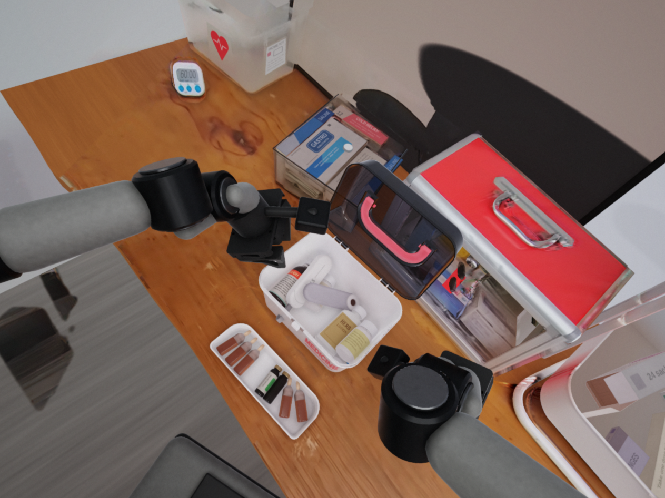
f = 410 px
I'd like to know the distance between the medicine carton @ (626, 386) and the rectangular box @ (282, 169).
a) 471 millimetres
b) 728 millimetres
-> b) 728 millimetres
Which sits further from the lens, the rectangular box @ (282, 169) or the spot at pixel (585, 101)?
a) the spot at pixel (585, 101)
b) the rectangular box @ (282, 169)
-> b) the rectangular box @ (282, 169)
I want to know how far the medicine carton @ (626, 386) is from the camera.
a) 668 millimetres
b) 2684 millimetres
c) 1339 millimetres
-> a) 668 millimetres
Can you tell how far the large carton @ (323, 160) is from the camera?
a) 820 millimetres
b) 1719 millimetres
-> a) 820 millimetres
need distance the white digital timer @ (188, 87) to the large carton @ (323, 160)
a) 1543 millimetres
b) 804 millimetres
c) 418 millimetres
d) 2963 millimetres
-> c) 418 millimetres
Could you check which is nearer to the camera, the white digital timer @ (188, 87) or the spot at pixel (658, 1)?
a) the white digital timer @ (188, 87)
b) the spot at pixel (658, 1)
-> b) the spot at pixel (658, 1)
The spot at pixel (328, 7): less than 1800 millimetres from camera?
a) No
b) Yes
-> b) Yes
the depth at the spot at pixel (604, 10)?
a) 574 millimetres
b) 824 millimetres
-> a) 574 millimetres
